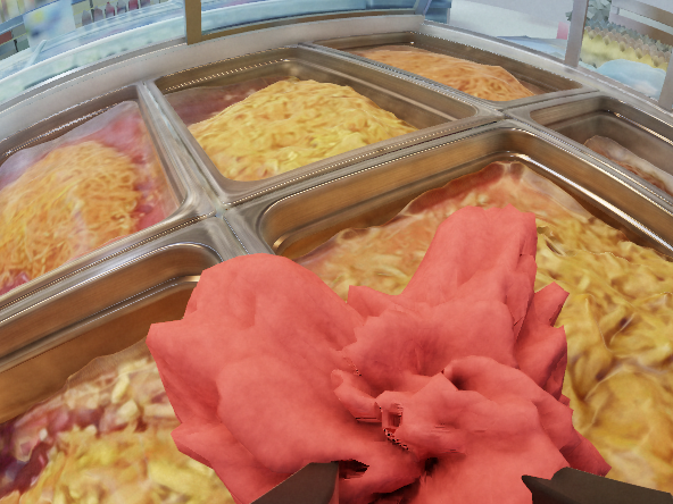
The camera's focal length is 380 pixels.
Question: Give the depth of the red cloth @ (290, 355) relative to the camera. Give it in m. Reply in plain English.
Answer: Maybe 0.069 m.

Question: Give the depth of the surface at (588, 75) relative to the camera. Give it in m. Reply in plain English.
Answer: Maybe 0.537 m.

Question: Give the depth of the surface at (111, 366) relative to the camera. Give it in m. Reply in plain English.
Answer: Maybe 0.234 m.

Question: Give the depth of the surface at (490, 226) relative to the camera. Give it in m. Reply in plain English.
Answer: Maybe 0.097 m.

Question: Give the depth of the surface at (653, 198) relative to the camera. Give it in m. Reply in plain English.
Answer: Maybe 0.254 m.

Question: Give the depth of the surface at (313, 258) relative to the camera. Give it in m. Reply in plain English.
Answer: Maybe 0.291 m.

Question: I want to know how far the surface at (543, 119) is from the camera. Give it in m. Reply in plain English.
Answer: It's 0.418 m away.

